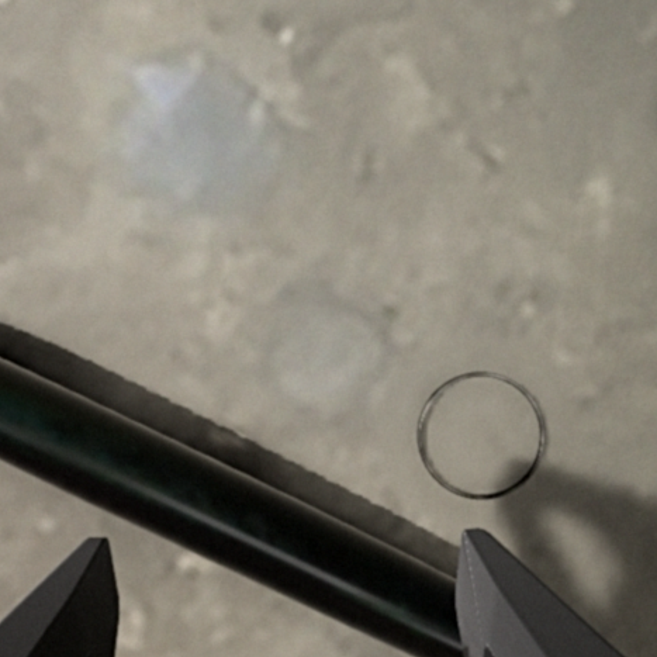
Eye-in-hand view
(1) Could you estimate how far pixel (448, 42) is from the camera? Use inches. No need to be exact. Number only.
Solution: 9
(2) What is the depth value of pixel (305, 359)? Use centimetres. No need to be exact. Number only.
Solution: 23
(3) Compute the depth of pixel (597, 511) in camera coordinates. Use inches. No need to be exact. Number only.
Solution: 9
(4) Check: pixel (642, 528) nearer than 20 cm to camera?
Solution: Nope.
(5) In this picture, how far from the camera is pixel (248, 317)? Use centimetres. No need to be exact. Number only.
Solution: 23
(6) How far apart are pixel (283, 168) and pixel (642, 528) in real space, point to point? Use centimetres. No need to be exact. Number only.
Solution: 15
